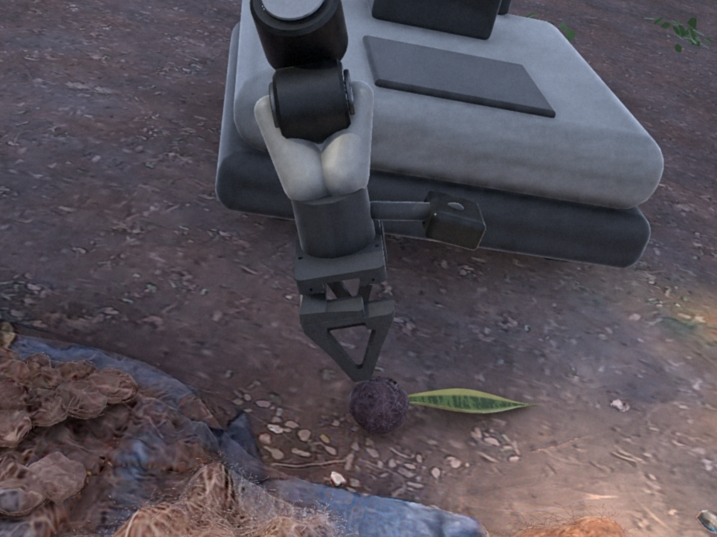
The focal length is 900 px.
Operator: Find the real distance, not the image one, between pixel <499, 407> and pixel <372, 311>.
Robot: 25 cm
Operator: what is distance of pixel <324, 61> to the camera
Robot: 64 cm
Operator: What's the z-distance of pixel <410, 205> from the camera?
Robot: 66 cm
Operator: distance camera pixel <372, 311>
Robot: 64 cm
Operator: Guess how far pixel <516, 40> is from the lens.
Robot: 119 cm
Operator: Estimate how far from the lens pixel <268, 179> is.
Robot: 92 cm
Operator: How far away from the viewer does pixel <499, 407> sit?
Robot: 84 cm
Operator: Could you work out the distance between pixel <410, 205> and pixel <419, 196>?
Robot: 29 cm
